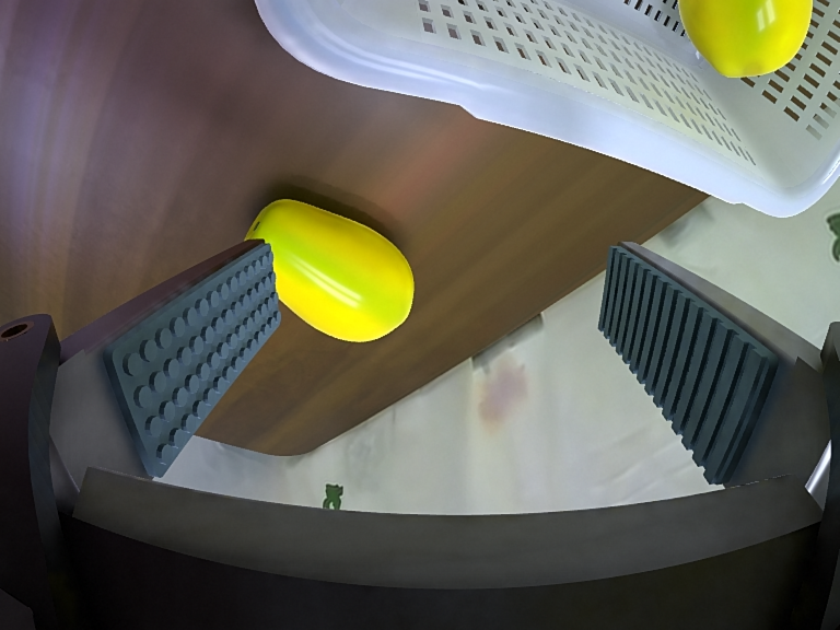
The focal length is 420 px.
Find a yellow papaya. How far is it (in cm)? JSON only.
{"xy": [311, 269], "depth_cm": 21.0}
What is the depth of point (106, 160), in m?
0.187
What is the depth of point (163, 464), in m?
0.054
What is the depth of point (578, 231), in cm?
29.1
